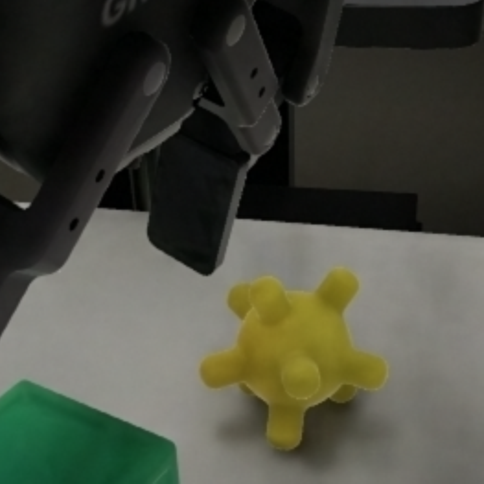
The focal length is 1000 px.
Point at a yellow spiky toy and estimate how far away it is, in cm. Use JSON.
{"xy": [276, 343], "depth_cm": 39.3}
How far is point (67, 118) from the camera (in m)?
0.16
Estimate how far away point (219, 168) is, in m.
0.24
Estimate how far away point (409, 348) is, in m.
0.47
